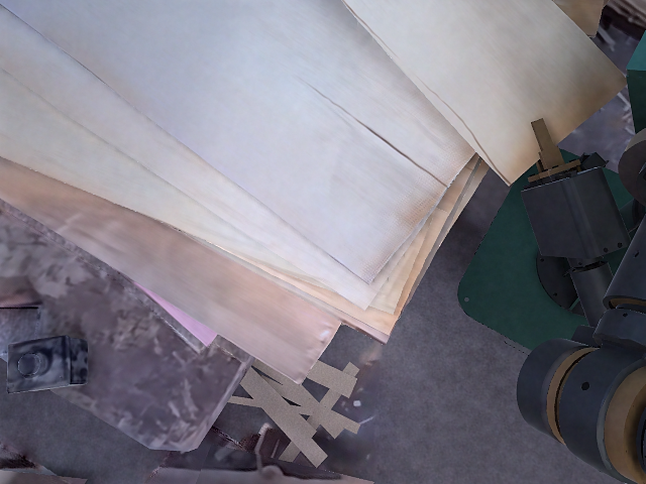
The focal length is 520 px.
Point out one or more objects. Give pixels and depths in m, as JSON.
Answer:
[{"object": "gray switch box", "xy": [40, 363], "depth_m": 0.727}, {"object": "cream veneer sheet", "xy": [489, 61], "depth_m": 0.605}, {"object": "wide veneer sheet", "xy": [91, 108], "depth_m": 0.792}]

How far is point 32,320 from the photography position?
81.5 cm

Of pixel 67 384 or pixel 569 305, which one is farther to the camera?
pixel 569 305

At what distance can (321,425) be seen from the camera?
4.839ft

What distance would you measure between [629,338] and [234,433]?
1.33 meters

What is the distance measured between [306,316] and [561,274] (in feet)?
2.66

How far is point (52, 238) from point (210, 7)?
0.45 metres

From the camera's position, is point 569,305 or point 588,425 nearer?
point 588,425

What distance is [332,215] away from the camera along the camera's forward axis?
27.27 inches

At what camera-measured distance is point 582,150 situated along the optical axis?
1558 mm

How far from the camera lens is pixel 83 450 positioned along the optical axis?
156.7 cm

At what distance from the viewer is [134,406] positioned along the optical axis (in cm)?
75.7

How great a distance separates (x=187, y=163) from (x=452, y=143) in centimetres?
37.6

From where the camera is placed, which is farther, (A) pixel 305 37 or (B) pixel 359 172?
(A) pixel 305 37

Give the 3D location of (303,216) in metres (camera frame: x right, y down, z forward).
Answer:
(-0.027, -0.035, 0.700)

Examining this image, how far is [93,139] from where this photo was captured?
0.79 m

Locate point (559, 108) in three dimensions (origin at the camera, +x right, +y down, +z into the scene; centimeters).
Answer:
(27.4, -15.5, 59.8)

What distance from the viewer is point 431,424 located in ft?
4.72
